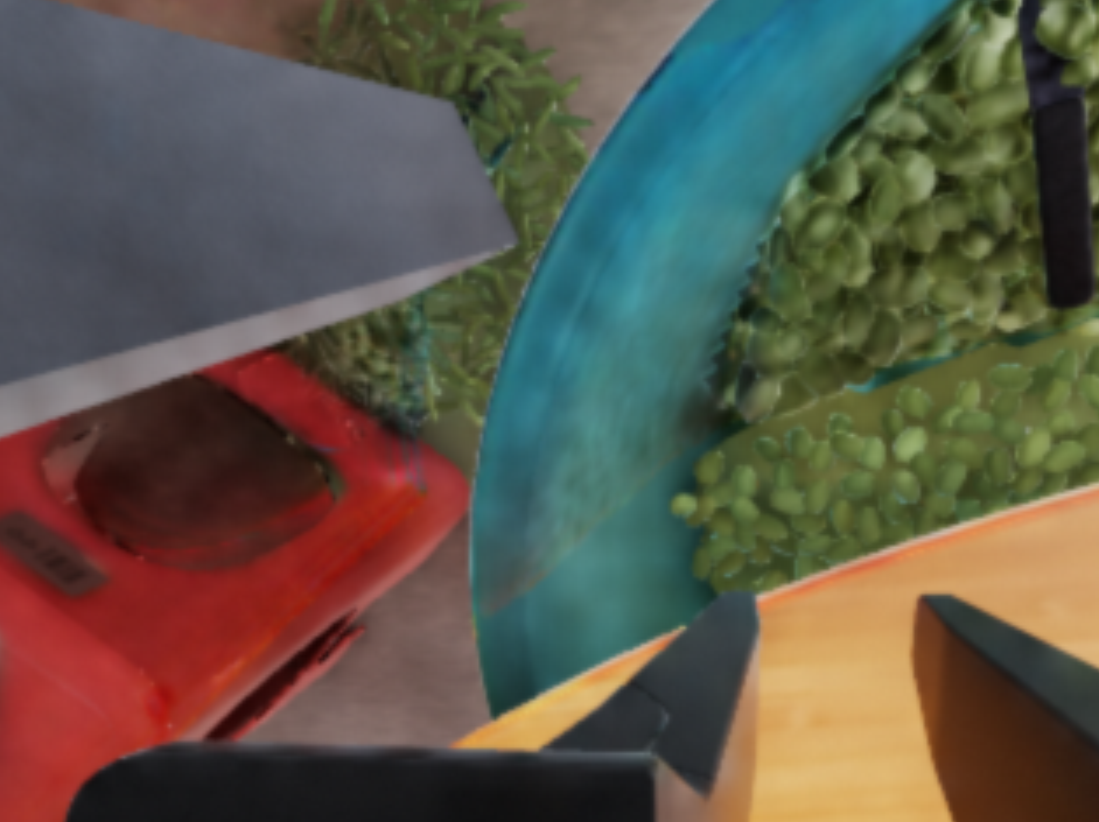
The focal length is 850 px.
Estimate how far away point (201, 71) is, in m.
0.429
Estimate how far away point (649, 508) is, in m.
0.306
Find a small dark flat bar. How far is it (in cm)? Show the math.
Position in the image: (1055, 106)
Edge pixels: (1051, 52), (1076, 307)
Size in the image = sqrt((1076 - 1051)**2 + (307 - 52)**2) = 256 px
Real size ~ 7.2 cm
Depth = focal length * real size / size in the image = 850 * 7.2 / 256 = 23.9 cm
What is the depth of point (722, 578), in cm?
34.6
